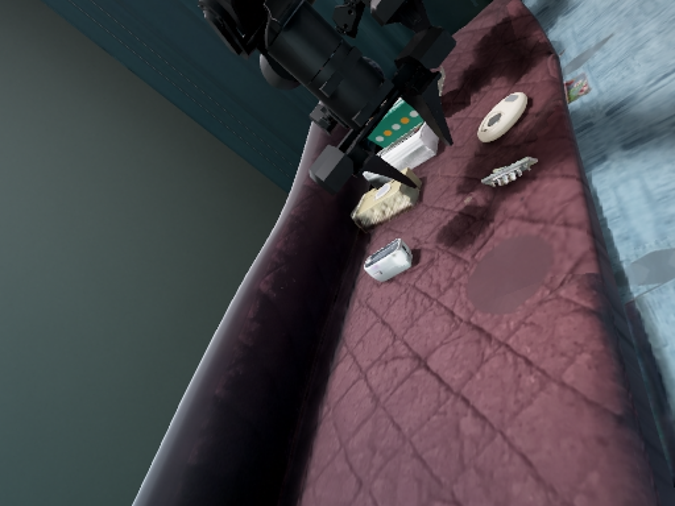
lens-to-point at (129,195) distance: 1.54 metres
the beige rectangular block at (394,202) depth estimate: 0.59 metres
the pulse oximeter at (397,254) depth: 0.48 metres
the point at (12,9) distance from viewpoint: 1.54 metres
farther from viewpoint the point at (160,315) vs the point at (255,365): the point at (160,315)
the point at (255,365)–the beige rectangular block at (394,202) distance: 0.30 metres
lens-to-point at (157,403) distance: 1.31 metres
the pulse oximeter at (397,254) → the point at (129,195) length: 1.38 metres
